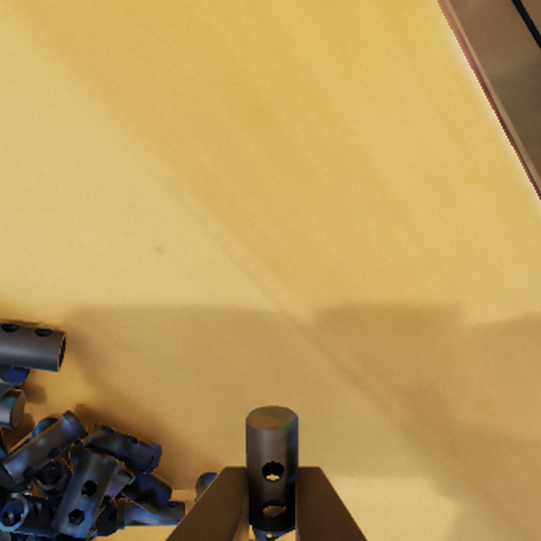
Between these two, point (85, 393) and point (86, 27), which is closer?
point (86, 27)

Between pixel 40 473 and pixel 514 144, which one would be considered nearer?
pixel 514 144

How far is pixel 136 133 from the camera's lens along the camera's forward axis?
0.403 ft

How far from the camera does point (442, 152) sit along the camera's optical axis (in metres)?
0.12

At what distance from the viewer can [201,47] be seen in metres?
0.11

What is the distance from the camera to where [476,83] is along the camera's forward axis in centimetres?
11.4

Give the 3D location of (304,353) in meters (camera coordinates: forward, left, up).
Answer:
(0.162, -0.007, -0.018)

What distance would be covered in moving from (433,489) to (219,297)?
0.09 m

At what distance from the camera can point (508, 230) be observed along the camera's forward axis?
135 millimetres

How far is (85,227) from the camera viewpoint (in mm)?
138

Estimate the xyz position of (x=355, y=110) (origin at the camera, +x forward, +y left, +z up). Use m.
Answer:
(0.118, -0.013, 0.025)

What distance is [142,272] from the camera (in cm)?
14.6

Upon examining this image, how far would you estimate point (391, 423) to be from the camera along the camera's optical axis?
0.18 metres

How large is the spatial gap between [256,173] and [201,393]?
0.212ft

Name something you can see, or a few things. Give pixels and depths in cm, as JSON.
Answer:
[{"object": "dark grey sleeve", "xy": [24, 353], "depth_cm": 15.2}]

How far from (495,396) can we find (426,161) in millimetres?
70

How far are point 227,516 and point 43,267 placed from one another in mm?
64

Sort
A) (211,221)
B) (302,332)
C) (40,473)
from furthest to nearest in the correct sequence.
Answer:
1. (40,473)
2. (302,332)
3. (211,221)
